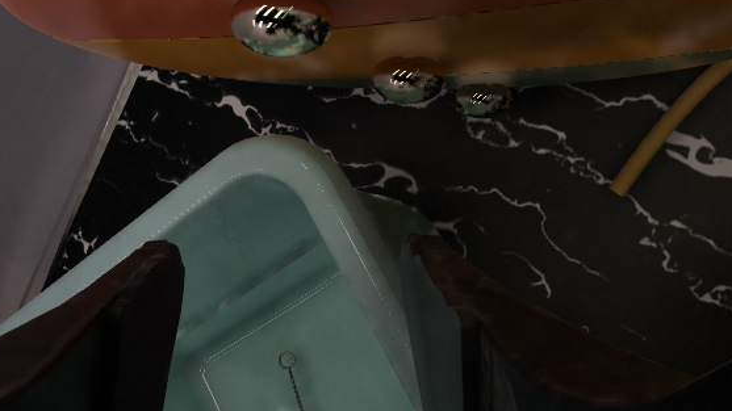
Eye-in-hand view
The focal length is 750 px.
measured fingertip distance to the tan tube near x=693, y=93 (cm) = 23.2
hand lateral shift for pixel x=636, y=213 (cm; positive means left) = -14.2
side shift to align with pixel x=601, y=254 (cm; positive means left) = -12.9
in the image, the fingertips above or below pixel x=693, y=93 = below
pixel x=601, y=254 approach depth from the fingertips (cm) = 9.6
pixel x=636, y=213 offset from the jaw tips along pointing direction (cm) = 10.5
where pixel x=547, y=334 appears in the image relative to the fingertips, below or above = below
